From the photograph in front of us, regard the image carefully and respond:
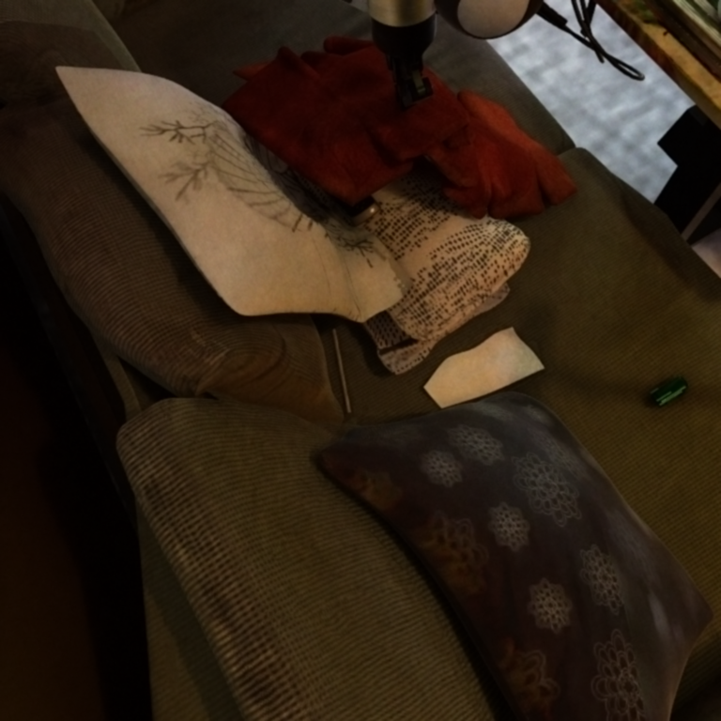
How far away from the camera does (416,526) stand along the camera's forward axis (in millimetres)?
766

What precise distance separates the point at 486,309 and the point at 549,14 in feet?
1.565

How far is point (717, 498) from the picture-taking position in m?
1.051

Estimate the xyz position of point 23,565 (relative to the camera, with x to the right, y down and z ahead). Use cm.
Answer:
(-45.8, 27.9, 95.2)

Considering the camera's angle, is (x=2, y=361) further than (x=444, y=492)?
Yes

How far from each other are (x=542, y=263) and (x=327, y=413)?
1.502 feet

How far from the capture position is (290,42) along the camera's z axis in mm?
1432

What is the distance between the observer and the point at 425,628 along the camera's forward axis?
0.743 metres

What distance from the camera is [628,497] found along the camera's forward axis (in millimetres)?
1069

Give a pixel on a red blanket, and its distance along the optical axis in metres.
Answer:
(477, 152), 1.068 metres

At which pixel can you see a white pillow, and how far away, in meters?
[248,248], 0.805 meters

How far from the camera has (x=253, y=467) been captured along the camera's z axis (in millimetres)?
726

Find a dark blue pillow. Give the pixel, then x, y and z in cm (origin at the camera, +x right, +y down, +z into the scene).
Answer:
(532,505), at (20.0, 16.8, 81.1)

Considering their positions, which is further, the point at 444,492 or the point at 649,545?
the point at 649,545

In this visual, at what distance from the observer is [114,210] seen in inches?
33.11

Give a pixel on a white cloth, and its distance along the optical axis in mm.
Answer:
(477, 364), 1161 mm

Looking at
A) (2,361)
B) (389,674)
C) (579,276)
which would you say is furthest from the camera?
(2,361)

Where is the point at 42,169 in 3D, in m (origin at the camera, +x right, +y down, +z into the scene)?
(-0.400, -0.240, 0.879)

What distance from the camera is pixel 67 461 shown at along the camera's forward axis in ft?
4.377

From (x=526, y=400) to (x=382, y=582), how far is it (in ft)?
1.462

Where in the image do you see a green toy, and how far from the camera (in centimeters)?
(665, 394), 107.7 centimeters

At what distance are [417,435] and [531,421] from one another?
23.3 centimetres
